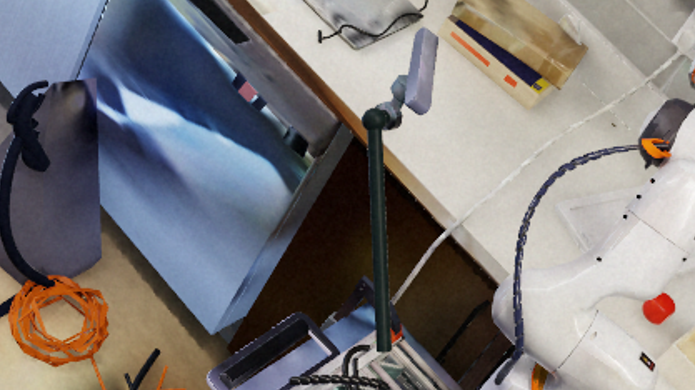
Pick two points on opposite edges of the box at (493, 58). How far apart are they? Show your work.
Actual span ≈ 25.6 cm
Edges: (445, 18), (542, 99)
Span in the image = √((542 − 445)² + (99 − 18)²) = 126 px
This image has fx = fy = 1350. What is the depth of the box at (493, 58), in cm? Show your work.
Distance = focal length × actual span / span in the image = 1350 × 25.6 / 126 = 274.3 cm
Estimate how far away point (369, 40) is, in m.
2.600
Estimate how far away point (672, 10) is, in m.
2.703
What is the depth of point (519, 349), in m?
1.838
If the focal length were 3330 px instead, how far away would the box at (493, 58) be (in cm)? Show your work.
Distance = focal length × actual span / span in the image = 3330 × 25.6 / 126 = 676.6 cm
